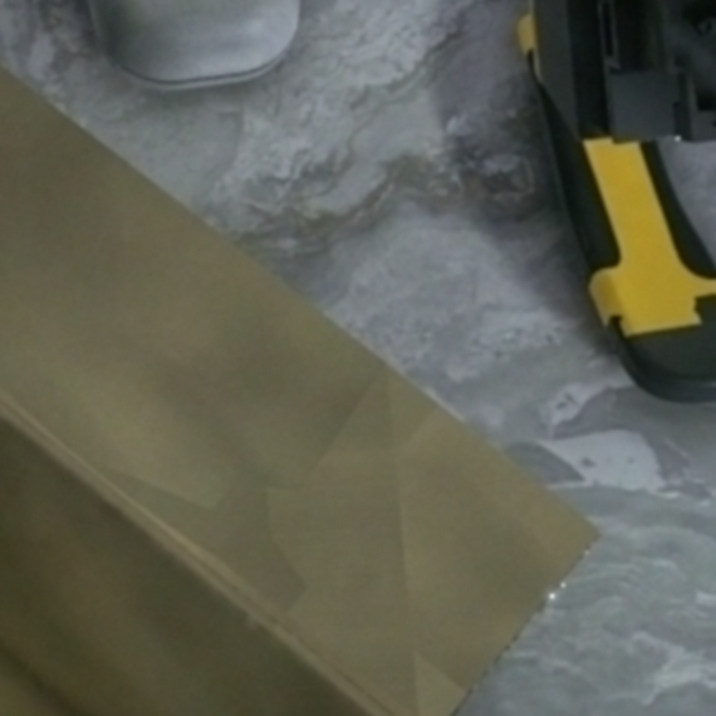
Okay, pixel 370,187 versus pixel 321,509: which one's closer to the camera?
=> Pixel 321,509
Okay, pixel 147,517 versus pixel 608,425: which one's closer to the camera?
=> Pixel 147,517
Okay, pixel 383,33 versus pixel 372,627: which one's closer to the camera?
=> Pixel 372,627
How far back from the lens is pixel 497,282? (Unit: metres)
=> 0.81 meters
